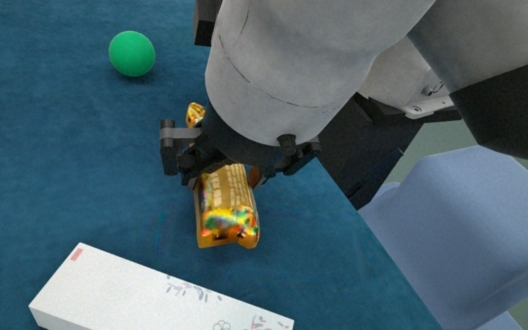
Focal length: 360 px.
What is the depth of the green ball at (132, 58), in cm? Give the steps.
Physical span ≈ 6.2 cm
Opposite edges: (132, 31), (132, 76)
Apparent span = 76 - 31 = 45 px
Distance = focal length · physical span / apparent span = 360 · 6.2 / 45 = 49.6 cm
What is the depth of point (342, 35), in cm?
14.0
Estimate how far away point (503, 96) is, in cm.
15.8
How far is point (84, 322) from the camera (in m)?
0.263
